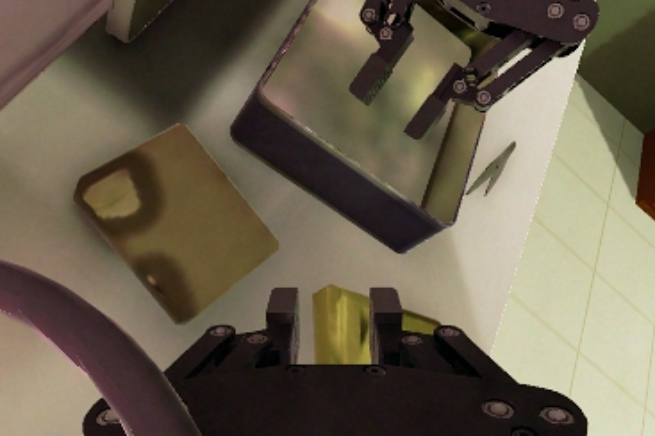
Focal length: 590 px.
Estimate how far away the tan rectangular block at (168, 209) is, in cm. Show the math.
Actual span ≈ 8.3 cm
Edge pixels: (123, 153), (230, 287)
Span in the image = sqrt((230 - 123)^2 + (287 - 153)^2) = 171 px
Depth = focal length * actual span / span in the image = 590 * 8.3 / 171 = 28.6 cm
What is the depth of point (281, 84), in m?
0.379
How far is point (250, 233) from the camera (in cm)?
30.7
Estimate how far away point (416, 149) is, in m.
0.422
